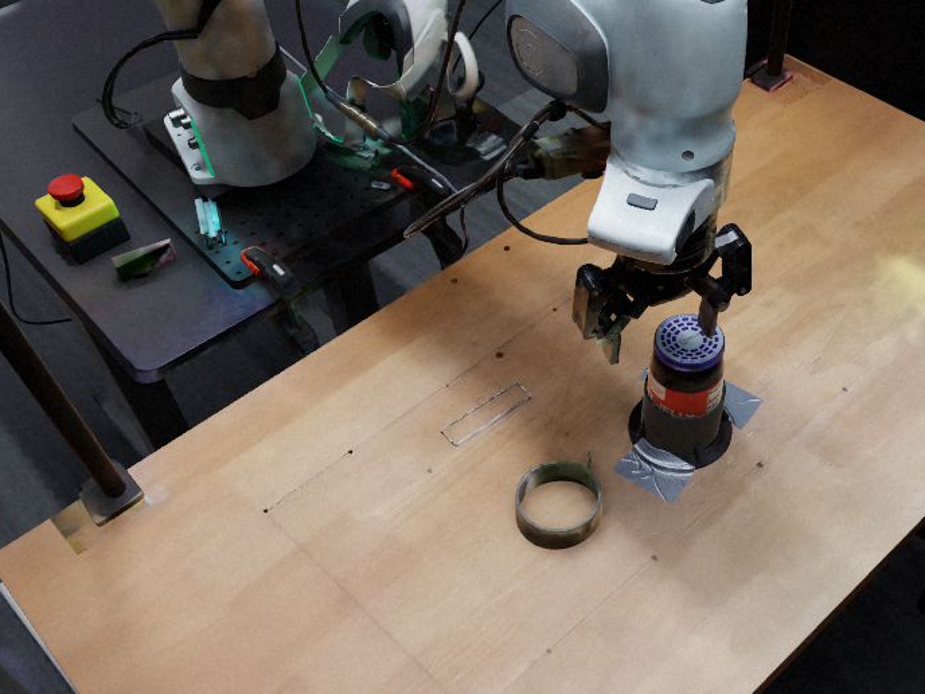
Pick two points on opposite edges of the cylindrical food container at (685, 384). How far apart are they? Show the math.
True size ≈ 6.9 cm
Edge pixels: (648, 381), (721, 388)
Size in the image = sqrt((721 - 648)^2 + (388 - 381)^2) = 73 px
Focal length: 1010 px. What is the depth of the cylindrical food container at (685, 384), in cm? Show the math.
Depth = focal length * true size / size in the image = 1010 * 6.9 / 73 = 95.5 cm
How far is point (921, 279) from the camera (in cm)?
115.9
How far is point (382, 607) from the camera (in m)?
0.916
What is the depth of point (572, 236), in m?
1.222
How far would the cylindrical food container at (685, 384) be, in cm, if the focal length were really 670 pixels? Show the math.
Depth = focal length * true size / size in the image = 670 * 6.9 / 73 = 63.3 cm
